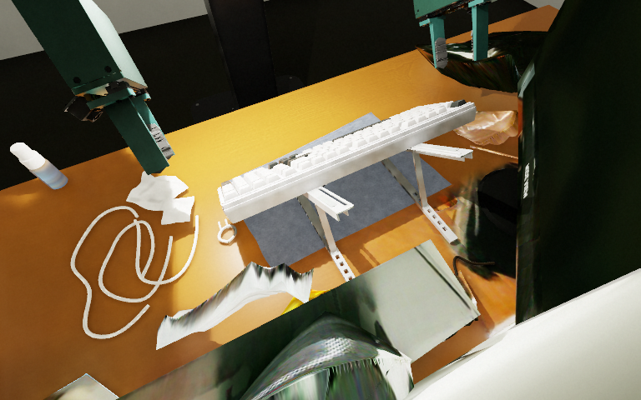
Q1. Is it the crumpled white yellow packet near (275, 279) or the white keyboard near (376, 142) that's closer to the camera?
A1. The crumpled white yellow packet.

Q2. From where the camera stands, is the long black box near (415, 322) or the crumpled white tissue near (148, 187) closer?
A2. The long black box.

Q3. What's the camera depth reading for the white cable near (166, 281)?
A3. 443 mm.

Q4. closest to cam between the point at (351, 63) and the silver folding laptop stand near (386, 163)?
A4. The silver folding laptop stand near (386, 163).

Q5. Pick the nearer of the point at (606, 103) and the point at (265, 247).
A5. The point at (606, 103).

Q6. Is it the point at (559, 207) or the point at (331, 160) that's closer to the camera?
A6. The point at (559, 207).

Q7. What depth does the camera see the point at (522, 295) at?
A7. 363 mm.

